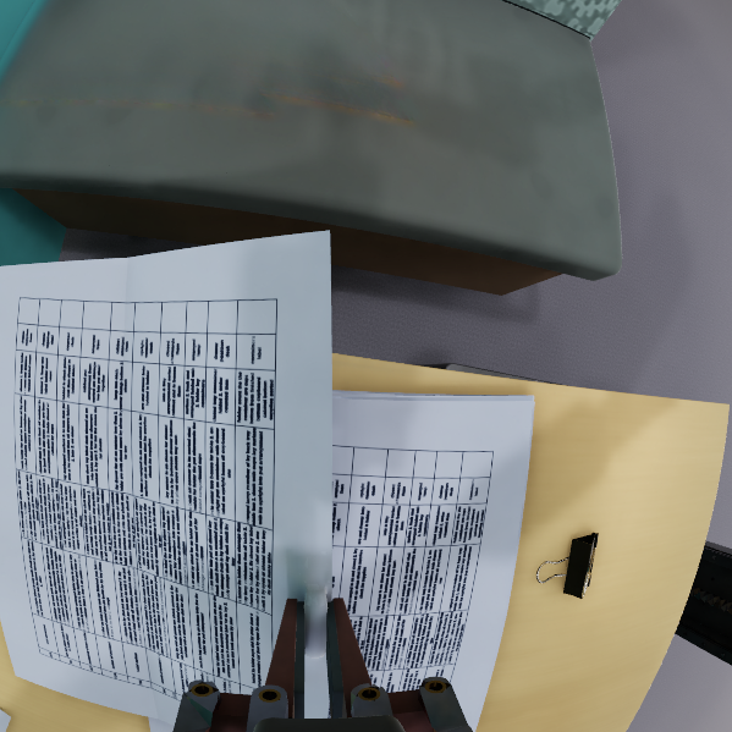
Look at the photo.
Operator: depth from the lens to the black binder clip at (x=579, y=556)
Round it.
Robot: About 0.25 meters
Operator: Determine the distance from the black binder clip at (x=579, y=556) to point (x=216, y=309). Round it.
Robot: About 0.27 meters
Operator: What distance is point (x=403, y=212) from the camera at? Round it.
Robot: About 0.55 meters
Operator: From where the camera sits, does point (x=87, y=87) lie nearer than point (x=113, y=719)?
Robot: No
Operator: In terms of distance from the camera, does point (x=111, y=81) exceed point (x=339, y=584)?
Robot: Yes
